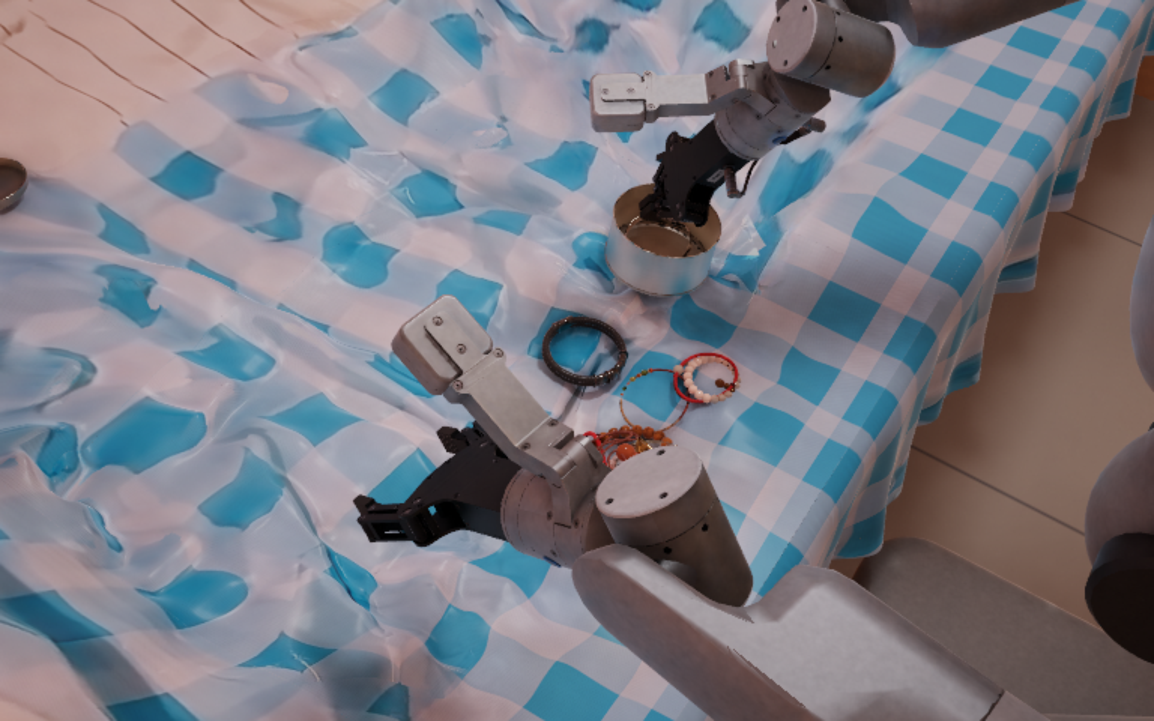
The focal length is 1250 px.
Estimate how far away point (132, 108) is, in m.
1.29
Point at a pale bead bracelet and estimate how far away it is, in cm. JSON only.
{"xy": [694, 364], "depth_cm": 108.9}
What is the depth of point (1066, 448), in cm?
173.8
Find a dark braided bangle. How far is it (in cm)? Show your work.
Location: (573, 380)
Edges: (544, 338), (624, 365)
Span in the image = √((624 − 544)² + (365 − 338)²) = 84 px
Actual span ≈ 7.5 cm
Depth = focal length × actual span ÷ span in the image = 1250 × 7.5 ÷ 84 = 111.6 cm
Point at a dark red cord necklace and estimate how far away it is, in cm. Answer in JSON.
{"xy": [622, 455], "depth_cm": 102.8}
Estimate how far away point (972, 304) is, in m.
1.20
